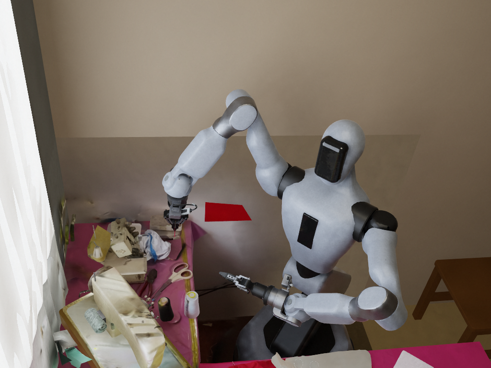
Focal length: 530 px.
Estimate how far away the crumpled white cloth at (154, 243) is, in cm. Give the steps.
Real size ≈ 12.1 cm
Endpoints: (152, 230), (157, 259)
Apparent size = sqrt((157 - 152)^2 + (259 - 230)^2) = 29 px
Depth = focal length * real size / apparent size = 530 * 12.1 / 29 = 221.1 cm
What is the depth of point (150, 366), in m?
1.611
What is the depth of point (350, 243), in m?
1.848
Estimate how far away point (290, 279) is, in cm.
183.2
